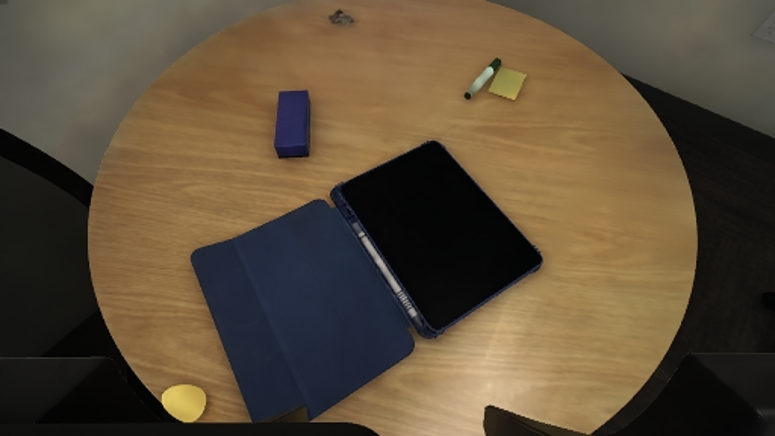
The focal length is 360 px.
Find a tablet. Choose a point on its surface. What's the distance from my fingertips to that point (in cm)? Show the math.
Where the fingertips would meet: at (395, 414), depth ≈ 14.8 cm
Tablet: at (450, 250), depth ≈ 48.4 cm
Forward = object depth - fingertip depth = 48.4 - 14.8 = 33.6 cm
Right of the fingertips ≈ 8.1 cm
Down from the fingertips ≈ -3.7 cm
Total distance = √(forward² + right² + down²) = √(33.6² + 8.1² + (-3.7)²) = 34.8 cm
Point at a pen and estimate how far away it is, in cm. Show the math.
Pixel: (377, 258)
Edges: (354, 222), (421, 326)
Apparent span = √((421 - 354)² + (326 - 222)²) = 124 px
Real span ≈ 16.6 cm
Depth = focal length · real span / apparent span = 360 · 16.6 / 124 = 48.2 cm
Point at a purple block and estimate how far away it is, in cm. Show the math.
Pixel: (292, 132)
Edges: (275, 124), (310, 124)
Apparent span = 310 - 275 = 35 px
Real span ≈ 5.5 cm
Depth = focal length · real span / apparent span = 360 · 5.5 / 35 = 56.6 cm
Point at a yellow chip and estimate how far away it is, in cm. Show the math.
Pixel: (191, 409)
Edges: (162, 403), (205, 403)
Apparent span = 205 - 162 = 43 px
Real span ≈ 4.7 cm
Depth = focal length · real span / apparent span = 360 · 4.7 / 43 = 39.3 cm
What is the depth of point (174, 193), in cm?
53.9
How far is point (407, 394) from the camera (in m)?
0.406
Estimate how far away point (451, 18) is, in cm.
76.8
